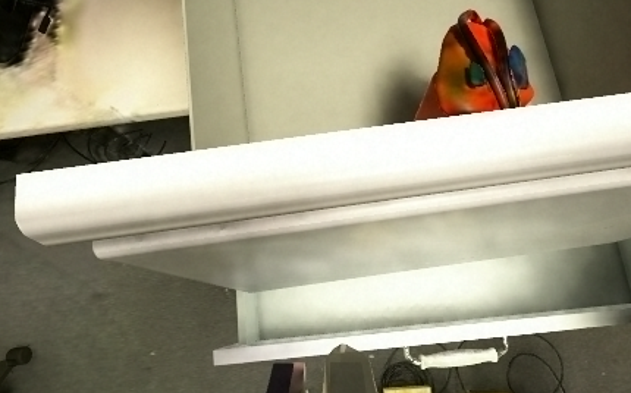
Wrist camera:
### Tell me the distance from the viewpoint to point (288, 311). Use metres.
0.56 metres.

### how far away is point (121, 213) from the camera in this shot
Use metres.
0.11 metres.

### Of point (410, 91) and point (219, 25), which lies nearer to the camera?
Point (219, 25).

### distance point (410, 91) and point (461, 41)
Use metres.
0.14 metres.

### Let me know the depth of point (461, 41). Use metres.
0.29 metres.

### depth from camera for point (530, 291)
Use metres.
0.55 metres.

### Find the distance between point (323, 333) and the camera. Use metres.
0.55 metres.

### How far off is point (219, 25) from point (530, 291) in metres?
0.53 metres.

